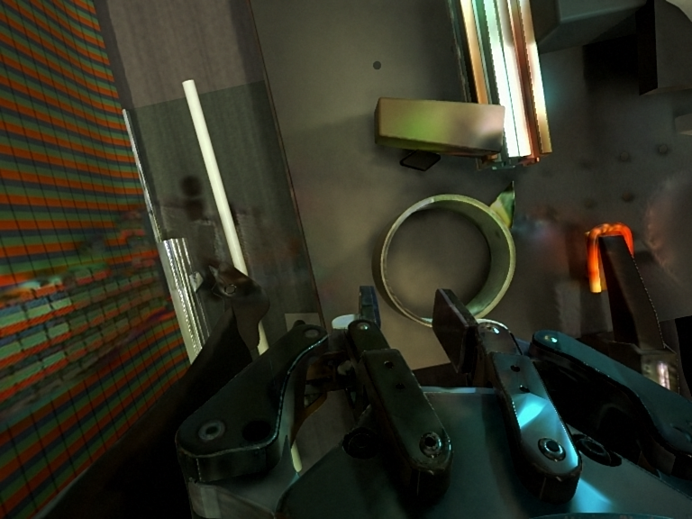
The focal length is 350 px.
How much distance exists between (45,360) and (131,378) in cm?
20.9

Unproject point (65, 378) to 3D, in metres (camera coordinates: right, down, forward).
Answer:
(-0.443, 0.189, 0.555)

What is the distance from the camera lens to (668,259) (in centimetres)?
24.0

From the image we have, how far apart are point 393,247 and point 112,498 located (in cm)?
38.9

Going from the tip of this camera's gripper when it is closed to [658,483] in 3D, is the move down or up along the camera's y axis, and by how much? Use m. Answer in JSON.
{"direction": "down", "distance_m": 0.025}

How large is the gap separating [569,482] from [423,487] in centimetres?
2.8

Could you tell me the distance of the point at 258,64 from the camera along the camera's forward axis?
101.3 centimetres

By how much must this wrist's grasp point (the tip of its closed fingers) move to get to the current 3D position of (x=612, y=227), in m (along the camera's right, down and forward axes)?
(0.133, -0.042, 0.040)

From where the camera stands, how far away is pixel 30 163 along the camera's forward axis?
577 mm

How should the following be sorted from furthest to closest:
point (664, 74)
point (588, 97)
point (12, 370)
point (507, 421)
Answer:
1. point (12, 370)
2. point (588, 97)
3. point (664, 74)
4. point (507, 421)

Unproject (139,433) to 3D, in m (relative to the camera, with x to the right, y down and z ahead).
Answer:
(-0.239, 0.202, 0.407)

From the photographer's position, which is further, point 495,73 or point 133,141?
point 133,141

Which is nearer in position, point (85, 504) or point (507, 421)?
point (507, 421)

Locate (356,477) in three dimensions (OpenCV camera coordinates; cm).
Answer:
(0.2, 4.5, 7.3)

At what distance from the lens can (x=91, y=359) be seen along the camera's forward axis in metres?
0.62

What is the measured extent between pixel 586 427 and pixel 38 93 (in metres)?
0.88

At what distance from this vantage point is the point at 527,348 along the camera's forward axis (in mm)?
126

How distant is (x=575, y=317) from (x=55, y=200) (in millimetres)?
775

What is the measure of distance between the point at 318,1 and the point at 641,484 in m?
0.26

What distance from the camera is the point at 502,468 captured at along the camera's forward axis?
0.247ft

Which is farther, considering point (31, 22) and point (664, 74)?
point (31, 22)

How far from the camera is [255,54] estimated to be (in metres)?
1.01

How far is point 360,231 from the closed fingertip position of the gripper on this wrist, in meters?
0.07

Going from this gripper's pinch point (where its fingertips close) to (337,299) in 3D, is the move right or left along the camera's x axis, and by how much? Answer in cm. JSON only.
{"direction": "left", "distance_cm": 3.4}

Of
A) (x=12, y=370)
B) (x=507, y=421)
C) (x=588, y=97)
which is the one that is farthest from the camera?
(x=12, y=370)

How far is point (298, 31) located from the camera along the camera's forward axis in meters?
0.22

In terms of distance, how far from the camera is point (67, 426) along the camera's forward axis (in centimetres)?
54.1
